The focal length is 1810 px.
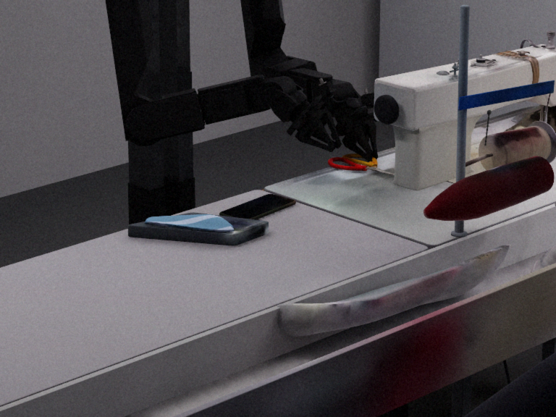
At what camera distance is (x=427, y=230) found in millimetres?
3632

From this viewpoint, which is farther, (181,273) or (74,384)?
(181,273)

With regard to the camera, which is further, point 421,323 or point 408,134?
point 408,134

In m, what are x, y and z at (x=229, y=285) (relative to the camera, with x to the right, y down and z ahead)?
(-0.089, 0.142, 3.351)

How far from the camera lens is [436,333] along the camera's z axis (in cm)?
314.0

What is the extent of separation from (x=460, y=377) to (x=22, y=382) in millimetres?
788

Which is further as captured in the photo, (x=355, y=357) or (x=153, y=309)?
(x=153, y=309)

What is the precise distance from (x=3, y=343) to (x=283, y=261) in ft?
2.03

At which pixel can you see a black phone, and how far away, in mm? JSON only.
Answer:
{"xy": [265, 203], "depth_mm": 3761}

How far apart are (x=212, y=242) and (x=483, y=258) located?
0.53 meters

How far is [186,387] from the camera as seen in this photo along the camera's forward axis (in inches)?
123.44

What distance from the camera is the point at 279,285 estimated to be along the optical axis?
10.996 ft

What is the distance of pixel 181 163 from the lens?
14.295ft

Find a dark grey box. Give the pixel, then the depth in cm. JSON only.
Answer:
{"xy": [250, 231], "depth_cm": 356.7}

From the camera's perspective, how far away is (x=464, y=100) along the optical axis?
11.444ft

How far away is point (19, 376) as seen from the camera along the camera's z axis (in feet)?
9.76

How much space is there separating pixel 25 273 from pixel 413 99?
0.92 metres

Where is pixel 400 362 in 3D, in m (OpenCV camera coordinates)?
(0.209, 0.262, 3.090)

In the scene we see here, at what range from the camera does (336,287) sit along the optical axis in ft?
10.99
